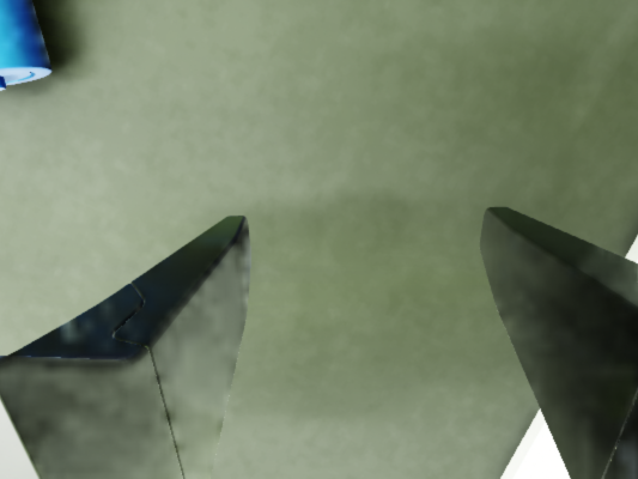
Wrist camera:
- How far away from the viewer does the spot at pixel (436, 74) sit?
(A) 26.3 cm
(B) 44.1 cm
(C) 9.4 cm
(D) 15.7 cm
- D
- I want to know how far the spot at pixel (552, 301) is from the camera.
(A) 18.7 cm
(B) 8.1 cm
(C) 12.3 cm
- B
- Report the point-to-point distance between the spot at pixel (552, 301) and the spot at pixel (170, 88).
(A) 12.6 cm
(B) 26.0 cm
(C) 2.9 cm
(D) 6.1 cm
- A
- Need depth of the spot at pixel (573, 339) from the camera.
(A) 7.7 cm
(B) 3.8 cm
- A
